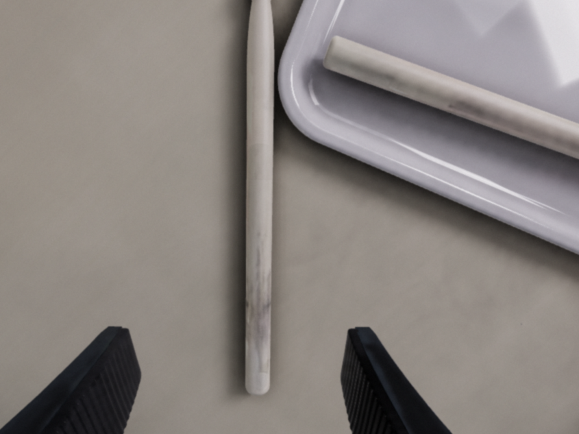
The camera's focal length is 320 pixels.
[request] What is the distance between the camera and the wooden drumstick located at <353, 66> (cm)? Answer in a sentence.
[reply] Its depth is about 16.0 cm.
[request] I'd like the distance from the camera to the spot at <413, 374>. Use cm. Tell me briefly.
[reply] Roughly 19.4 cm from the viewpoint.
[request] Camera-wise, the spot at <547, 425> or the spot at <99, 286>, which is closer? Answer in a sentence.
[reply] That's the spot at <99, 286>.
[request] From the camera, how far is the spot at <543, 65> (cm)? Answer in a sentence.
[reply] The spot at <543, 65> sits about 18.4 cm away.
[request] quick q: the spot at <310, 417> under 30 cm from the cam?
[reply] Yes.
